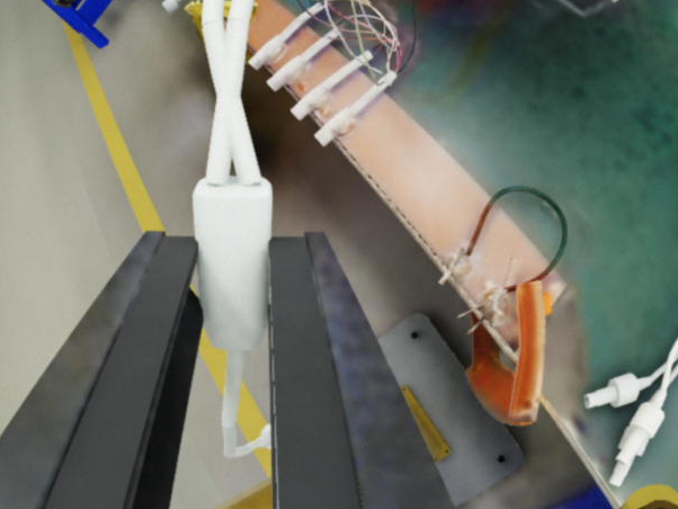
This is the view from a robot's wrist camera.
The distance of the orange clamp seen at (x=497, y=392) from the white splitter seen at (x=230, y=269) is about 0.270 meters.
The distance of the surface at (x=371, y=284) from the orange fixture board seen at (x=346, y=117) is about 0.785 meters.
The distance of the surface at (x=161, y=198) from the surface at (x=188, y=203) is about 0.120 meters.
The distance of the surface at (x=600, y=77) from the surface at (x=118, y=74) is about 1.813 meters.
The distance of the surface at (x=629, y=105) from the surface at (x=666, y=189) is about 0.068 meters.
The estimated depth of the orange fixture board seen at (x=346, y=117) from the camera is 0.334 meters.
